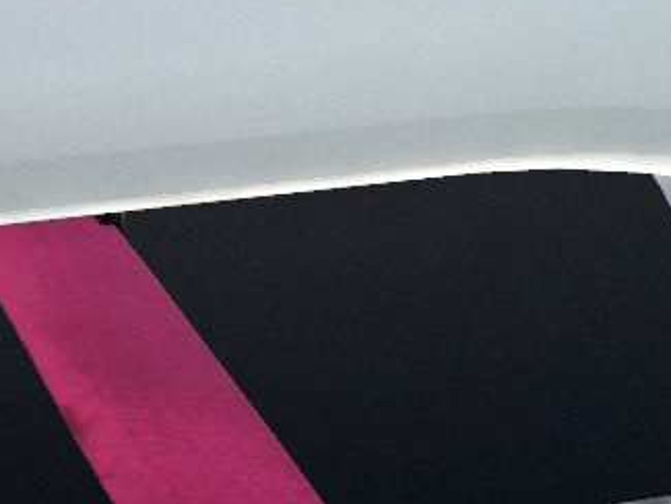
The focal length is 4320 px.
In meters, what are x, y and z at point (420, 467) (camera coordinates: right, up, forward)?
(0.048, -0.123, 2.472)

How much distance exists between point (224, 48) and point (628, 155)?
0.100ft

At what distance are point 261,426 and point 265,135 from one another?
28.3 cm

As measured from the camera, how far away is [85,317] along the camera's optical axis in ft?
1.839

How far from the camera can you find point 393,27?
0.251 m

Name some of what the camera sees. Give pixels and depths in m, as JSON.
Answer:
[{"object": "magenta fabric strips", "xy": [100, 317], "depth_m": 0.561}]

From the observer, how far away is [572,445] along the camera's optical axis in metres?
2.509

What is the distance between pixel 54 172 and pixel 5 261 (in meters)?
0.332

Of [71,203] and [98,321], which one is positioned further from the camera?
[98,321]

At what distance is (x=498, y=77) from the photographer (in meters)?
0.255

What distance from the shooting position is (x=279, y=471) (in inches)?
20.40

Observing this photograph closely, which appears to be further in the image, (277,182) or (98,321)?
(98,321)

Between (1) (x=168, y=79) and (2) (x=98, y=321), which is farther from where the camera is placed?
(2) (x=98, y=321)

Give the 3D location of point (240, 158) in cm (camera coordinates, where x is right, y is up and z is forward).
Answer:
(-0.6, 0.5, 25.1)

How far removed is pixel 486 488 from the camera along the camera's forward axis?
2448 millimetres

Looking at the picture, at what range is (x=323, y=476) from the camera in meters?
2.457

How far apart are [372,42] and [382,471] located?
2.218 metres

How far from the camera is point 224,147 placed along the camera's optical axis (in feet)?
0.819
